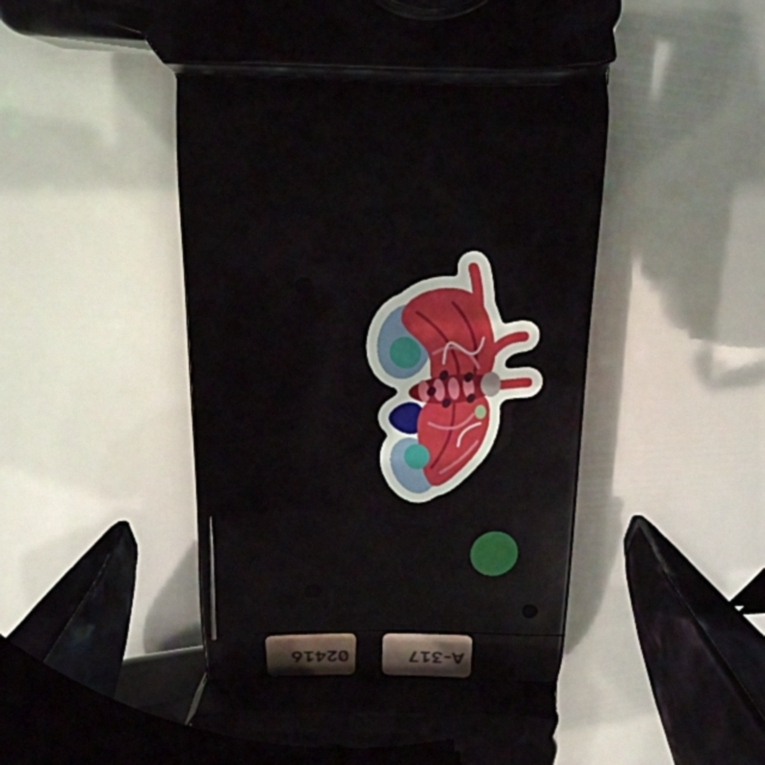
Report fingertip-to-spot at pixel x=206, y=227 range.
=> 67 mm
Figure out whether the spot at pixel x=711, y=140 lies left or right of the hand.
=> right
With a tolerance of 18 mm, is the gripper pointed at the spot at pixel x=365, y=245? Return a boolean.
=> false
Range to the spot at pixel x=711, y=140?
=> 146 mm
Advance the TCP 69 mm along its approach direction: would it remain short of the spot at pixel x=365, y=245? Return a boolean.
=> false
